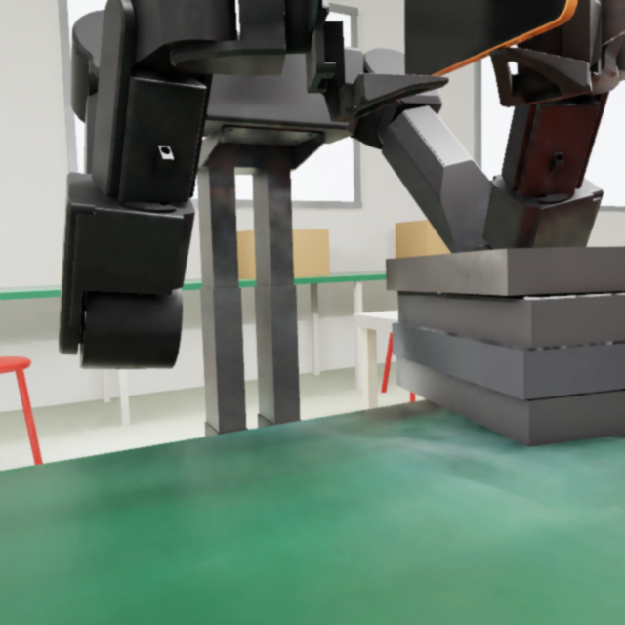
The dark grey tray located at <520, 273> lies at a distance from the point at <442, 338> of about 114 mm.
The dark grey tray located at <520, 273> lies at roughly 418 mm from the camera.
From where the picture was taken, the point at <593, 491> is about 340 mm away.
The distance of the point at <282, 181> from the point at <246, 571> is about 777 mm.
